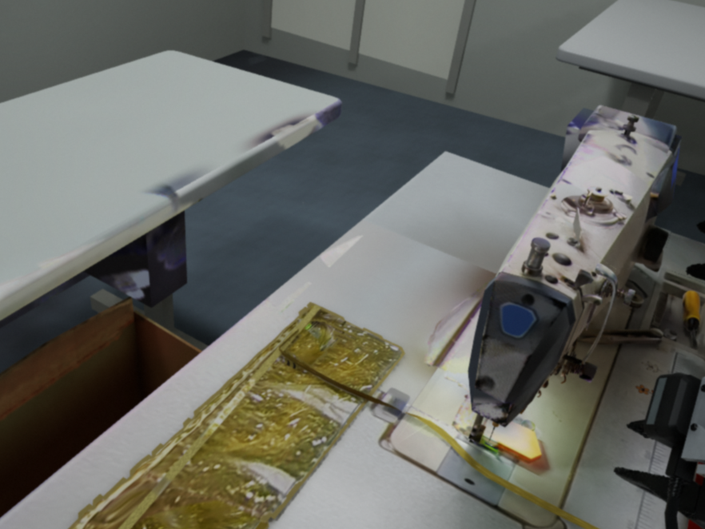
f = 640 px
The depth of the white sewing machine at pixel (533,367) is 55.6 cm.
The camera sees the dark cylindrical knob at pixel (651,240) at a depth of 83.3 cm.
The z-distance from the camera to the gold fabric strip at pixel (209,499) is 57.4 cm.
